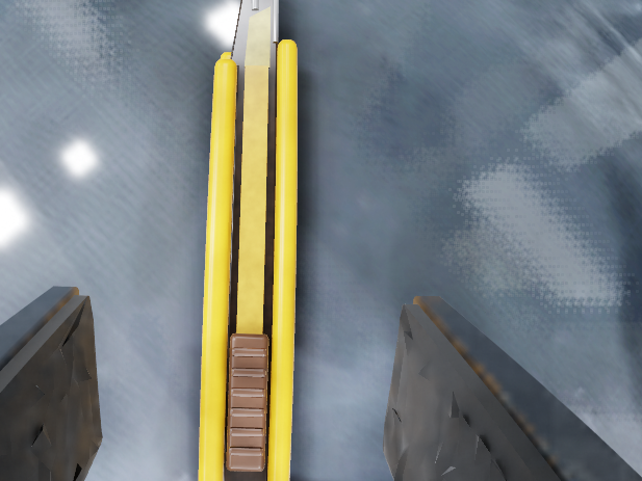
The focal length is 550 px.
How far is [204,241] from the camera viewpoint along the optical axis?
0.104m

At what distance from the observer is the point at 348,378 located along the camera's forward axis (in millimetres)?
103

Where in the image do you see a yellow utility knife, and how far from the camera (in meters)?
[263, 190], 0.099 meters

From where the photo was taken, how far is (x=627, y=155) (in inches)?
4.83

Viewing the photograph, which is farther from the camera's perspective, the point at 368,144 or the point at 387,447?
the point at 368,144

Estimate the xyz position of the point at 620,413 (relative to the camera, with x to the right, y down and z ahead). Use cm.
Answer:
(7.0, 3.8, 11.0)

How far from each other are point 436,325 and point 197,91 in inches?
2.83

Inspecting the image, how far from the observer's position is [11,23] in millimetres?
108

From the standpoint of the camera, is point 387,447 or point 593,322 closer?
point 387,447

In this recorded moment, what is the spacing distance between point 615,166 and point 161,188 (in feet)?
0.344

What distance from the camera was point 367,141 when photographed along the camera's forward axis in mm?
113

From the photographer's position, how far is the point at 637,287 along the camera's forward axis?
116 millimetres

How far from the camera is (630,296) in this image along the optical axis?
116 mm

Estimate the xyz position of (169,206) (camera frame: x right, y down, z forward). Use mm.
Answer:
(-30, -7, 105)

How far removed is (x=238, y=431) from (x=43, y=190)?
0.204 feet

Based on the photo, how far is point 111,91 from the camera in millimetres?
108

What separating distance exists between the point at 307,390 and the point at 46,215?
6.3 centimetres
